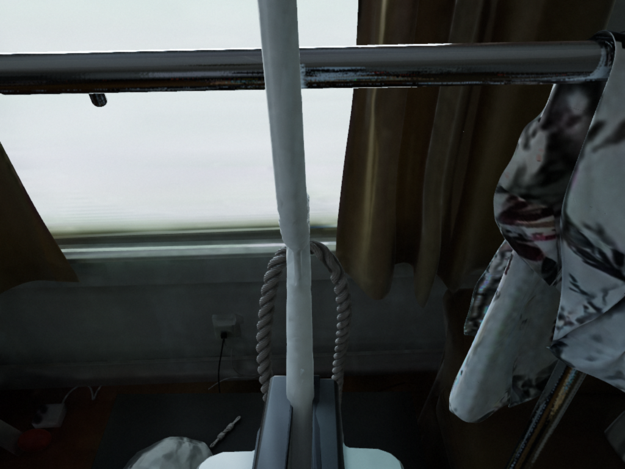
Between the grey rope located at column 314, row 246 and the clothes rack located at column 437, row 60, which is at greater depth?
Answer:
The grey rope
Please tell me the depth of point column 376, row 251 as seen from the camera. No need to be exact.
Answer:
124 cm
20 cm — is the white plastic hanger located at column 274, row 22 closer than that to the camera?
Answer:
Yes
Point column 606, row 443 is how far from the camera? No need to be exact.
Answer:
130 cm
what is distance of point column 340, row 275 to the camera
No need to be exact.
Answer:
35 cm
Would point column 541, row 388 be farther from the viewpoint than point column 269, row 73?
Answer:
Yes
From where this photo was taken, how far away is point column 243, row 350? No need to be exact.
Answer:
190 cm
